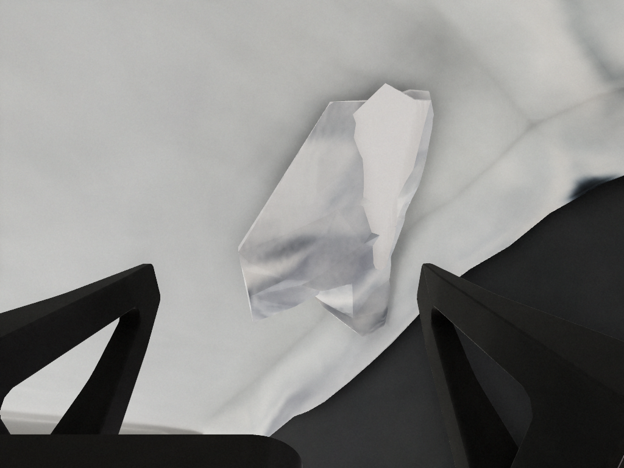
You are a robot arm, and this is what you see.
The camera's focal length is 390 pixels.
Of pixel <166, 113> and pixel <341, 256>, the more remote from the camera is pixel <341, 256>.
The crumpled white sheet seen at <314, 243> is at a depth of 12.9 centimetres.
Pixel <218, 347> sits 20.8 centimetres from the camera.
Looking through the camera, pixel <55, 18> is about 9.3 centimetres away.
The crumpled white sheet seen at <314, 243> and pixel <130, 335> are 6.1 centimetres apart.
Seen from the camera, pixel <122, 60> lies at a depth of 10.1 centimetres.
